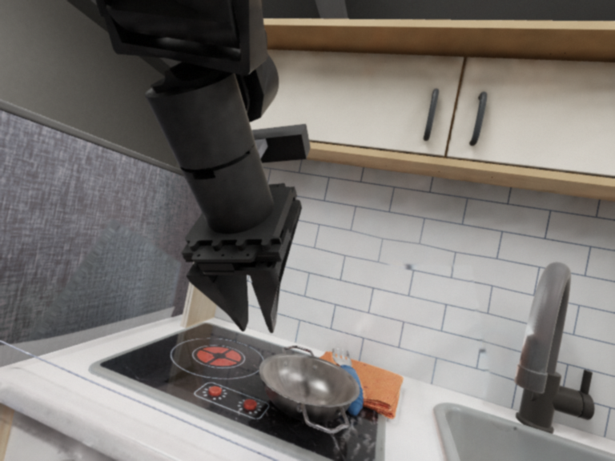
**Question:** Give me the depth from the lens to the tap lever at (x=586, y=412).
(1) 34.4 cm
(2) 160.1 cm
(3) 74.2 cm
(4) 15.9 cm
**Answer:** (1)

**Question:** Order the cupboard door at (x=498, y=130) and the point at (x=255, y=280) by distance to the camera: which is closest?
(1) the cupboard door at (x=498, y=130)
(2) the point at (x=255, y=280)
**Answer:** (2)

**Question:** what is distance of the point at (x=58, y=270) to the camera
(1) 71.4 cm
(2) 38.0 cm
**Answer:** (2)

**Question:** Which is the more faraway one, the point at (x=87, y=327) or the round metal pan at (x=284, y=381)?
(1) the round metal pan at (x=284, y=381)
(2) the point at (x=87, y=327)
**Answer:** (2)

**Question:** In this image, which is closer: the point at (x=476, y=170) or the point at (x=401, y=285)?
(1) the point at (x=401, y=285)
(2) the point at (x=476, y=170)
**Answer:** (2)

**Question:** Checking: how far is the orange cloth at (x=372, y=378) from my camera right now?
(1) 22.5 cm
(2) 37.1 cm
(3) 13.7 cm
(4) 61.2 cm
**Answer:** (2)

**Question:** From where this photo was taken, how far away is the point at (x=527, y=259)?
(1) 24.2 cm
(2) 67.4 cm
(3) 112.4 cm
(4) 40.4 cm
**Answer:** (4)

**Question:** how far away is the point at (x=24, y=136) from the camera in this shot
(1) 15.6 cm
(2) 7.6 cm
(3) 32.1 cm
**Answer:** (3)

